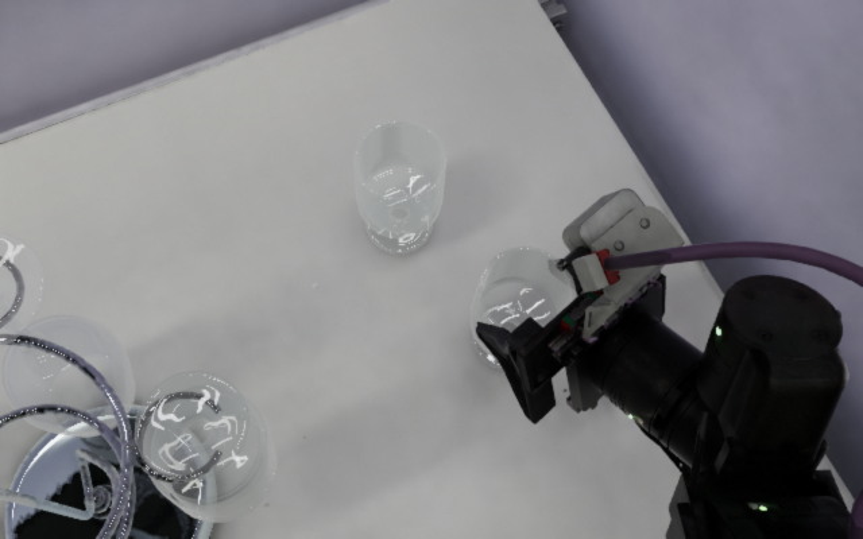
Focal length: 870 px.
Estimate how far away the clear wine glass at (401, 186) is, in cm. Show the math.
Actual size ≈ 6.5 cm
Edge pixels: (355, 186), (443, 186)
Size in the image = 443 − 355 = 88 px
Depth = focal length × actual size / size in the image = 870 × 6.5 / 88 = 64.3 cm
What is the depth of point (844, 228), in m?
0.61
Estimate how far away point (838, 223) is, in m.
0.61
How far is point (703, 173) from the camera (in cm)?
75.7
